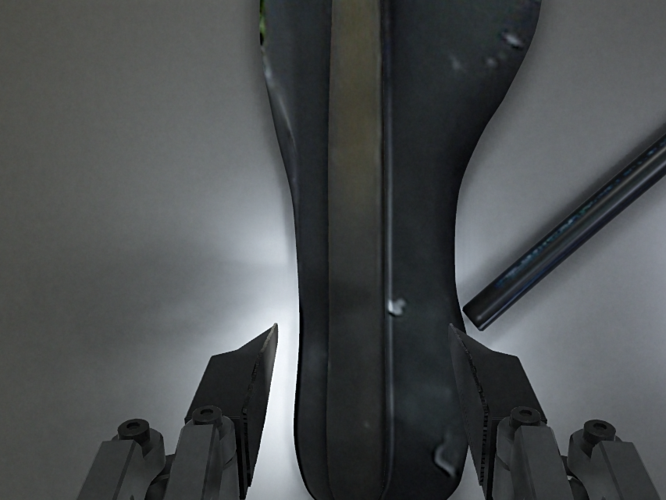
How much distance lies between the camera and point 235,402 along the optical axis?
0.472ft

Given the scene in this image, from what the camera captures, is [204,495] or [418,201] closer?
[204,495]

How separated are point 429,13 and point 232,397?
13.6cm

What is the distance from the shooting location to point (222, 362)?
16.0 cm

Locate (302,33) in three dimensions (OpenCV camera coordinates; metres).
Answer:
(-0.009, -0.068, 0.219)

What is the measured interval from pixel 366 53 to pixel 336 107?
1.9cm

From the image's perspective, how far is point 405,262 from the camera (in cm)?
22.7

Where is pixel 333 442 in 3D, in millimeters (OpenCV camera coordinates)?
(0, 64, 232)

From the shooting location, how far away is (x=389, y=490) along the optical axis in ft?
0.78

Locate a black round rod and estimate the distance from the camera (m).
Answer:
(636, 183), 0.215 m

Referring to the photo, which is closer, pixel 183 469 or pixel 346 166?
pixel 183 469

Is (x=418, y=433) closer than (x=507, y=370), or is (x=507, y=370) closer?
(x=507, y=370)

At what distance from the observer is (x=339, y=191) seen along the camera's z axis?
22.2cm

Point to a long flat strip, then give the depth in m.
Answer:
(350, 66), 0.217 m

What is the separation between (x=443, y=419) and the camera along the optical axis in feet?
0.76

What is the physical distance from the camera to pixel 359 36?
216 mm

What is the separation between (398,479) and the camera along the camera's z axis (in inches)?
9.29

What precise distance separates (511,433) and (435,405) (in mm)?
103

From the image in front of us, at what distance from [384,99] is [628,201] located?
8.3 cm
